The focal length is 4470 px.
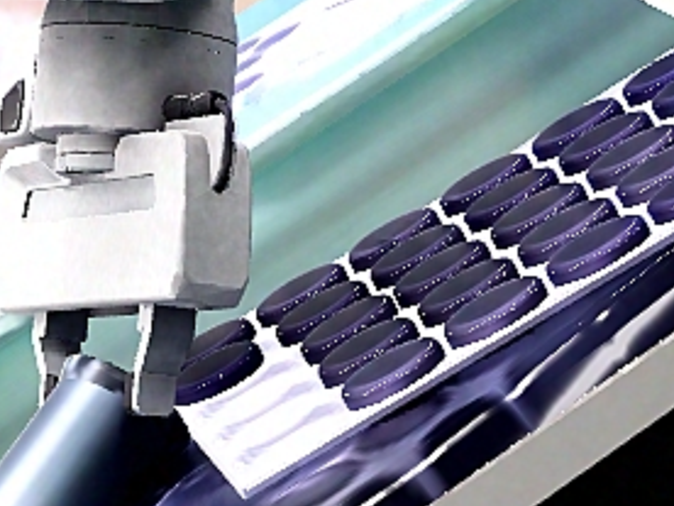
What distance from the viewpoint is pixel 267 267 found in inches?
95.81

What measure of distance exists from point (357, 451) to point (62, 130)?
0.703 feet

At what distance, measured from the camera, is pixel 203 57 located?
194.2cm

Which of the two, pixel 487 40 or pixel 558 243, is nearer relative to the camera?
pixel 558 243

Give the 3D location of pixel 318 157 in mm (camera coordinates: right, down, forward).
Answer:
(-11, -56, 2625)

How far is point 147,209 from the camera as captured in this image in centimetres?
190.8

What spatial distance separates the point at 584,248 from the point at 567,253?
0.034 ft

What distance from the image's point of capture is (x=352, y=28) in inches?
111.39

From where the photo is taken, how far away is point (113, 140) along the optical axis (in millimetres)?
1940

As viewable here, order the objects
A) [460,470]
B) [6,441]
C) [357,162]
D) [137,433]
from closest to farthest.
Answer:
1. [460,470]
2. [137,433]
3. [6,441]
4. [357,162]

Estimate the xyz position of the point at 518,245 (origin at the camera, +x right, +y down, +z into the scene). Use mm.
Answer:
(79, -3, 1946)

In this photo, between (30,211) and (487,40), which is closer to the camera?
(30,211)

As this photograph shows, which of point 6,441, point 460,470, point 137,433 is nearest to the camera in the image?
point 460,470

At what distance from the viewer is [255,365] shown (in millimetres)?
2023

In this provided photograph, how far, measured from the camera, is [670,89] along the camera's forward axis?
6.756 ft

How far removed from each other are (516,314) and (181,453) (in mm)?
188

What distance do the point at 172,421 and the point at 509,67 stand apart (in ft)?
2.237

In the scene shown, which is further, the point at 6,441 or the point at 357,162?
the point at 357,162

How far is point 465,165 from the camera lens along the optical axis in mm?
2409

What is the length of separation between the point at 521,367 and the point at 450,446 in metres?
0.046

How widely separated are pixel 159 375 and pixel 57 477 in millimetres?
63

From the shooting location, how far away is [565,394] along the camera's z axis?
5.983 ft

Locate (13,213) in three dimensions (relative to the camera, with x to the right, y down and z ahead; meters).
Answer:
(-0.147, -0.018, 2.029)
